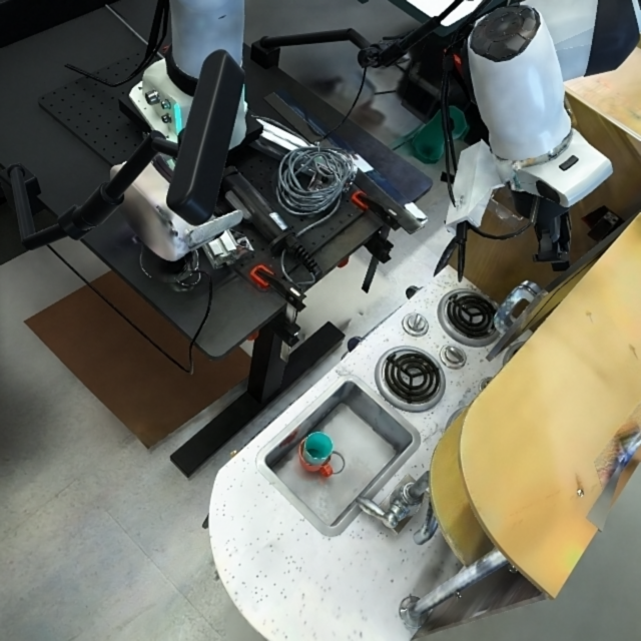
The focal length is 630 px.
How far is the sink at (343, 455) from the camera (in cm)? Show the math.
Real size ≈ 18.6 cm
Opposite edges: (300, 413), (379, 491)
Size in the image = sqrt((379 - 300)^2 + (491 - 413)^2) = 111 px
Distance = focal length * real size / size in the image = 630 * 18.6 / 111 = 105.6 cm
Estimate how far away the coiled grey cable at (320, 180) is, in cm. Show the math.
Real size ≈ 13.2 cm
Opposite edges: (277, 180), (349, 180)
Size in the image = 349 - 277 = 72 px
Distance = focal length * real size / size in the image = 630 * 13.2 / 72 = 115.5 cm
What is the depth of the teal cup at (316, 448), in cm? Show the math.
Real size ≈ 4.9 cm
Opposite edges: (304, 442), (329, 455)
Size in the image = sqrt((329 - 304)^2 + (455 - 442)^2) = 28 px
Distance = focal length * real size / size in the image = 630 * 4.9 / 28 = 110.2 cm
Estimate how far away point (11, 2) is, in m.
1.212
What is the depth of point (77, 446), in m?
1.552
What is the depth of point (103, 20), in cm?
135.9
